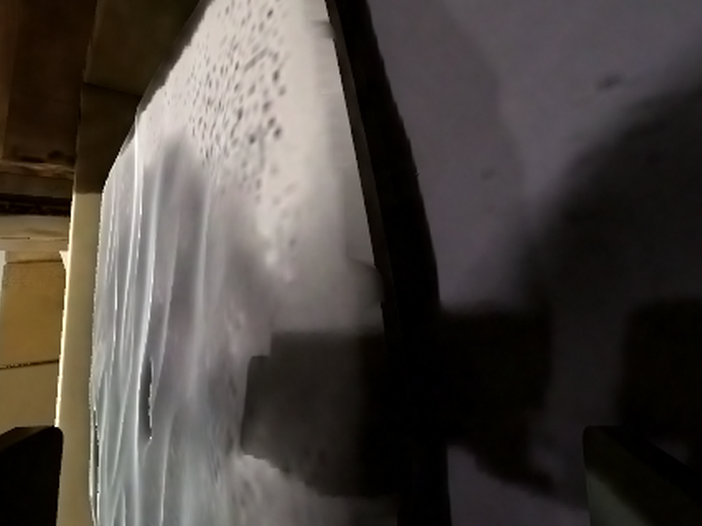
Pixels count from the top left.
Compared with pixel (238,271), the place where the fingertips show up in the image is lower.
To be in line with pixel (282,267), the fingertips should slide 0.6in to the left.
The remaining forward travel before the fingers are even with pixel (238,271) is 0.9in.
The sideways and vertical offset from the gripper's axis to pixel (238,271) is 1.1in to the left and 1.4in up.
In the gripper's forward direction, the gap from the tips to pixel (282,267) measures 0.6in.
